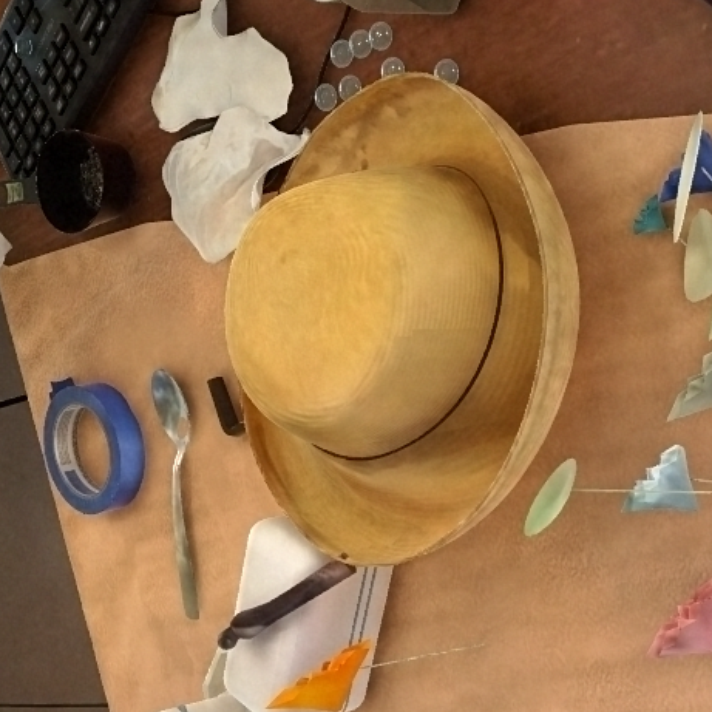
The black round container at column 64, row 149 and the straw sun hat at column 411, row 297 differ in depth, and the closer of them is the straw sun hat.
Looking at the surface at column 389, row 394 and the surface at column 305, row 34, what sits nearer the lens is the surface at column 389, row 394.
In camera coordinates, the surface at column 278, row 50 has a depth of 46.3 in.
The depth at the surface at column 499, row 284 is 39.7 in.
